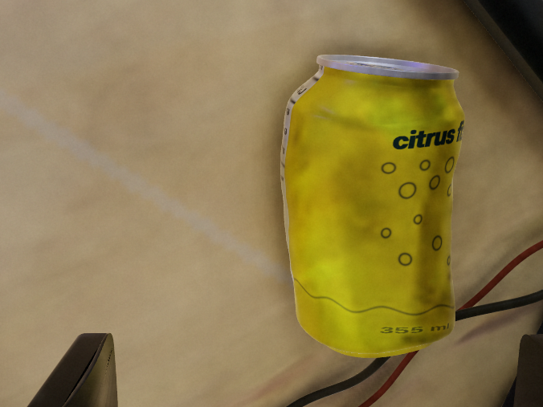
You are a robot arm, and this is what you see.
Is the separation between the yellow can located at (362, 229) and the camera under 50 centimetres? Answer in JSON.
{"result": true}

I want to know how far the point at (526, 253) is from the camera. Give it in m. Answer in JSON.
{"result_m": 0.302}

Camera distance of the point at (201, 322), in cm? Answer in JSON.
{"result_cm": 28.1}

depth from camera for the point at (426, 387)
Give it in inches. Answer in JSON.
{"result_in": 13.2}

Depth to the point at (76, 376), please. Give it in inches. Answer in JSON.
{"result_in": 4.1}

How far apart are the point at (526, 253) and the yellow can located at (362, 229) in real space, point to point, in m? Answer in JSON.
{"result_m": 0.123}

